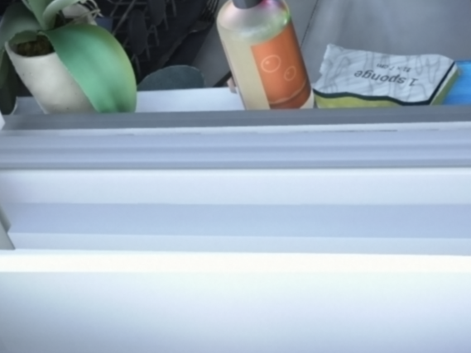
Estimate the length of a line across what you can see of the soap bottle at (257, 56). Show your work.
True size ≈ 6.5 cm
Opposite edges: (229, 65), (299, 45)
Apparent size = √((299 - 229)² + (65 - 45)²) = 73 px
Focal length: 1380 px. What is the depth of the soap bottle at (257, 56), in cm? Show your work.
Distance from the camera = focal length · true size / apparent size = 1380 · 6.5 / 73 = 122.9 cm
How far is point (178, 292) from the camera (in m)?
1.278
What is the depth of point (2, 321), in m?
1.382
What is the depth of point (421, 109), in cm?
113.9
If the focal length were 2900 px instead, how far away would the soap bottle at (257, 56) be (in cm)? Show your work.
Distance from the camera = focal length · true size / apparent size = 2900 · 6.5 / 73 = 258.2 cm
